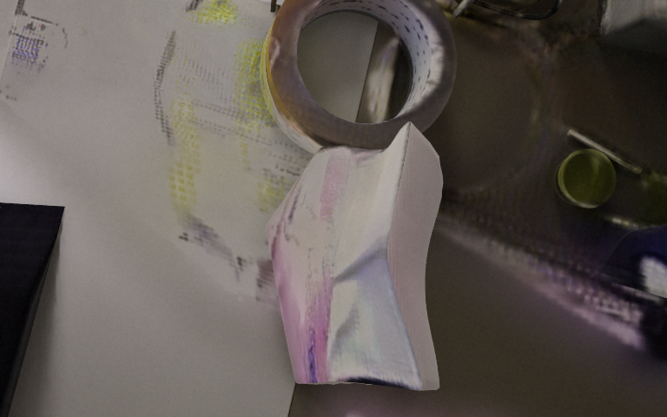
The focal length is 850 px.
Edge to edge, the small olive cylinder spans 1.5 in.
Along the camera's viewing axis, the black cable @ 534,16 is 20.9 in out.
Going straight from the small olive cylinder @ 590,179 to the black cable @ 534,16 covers 4.4 in.
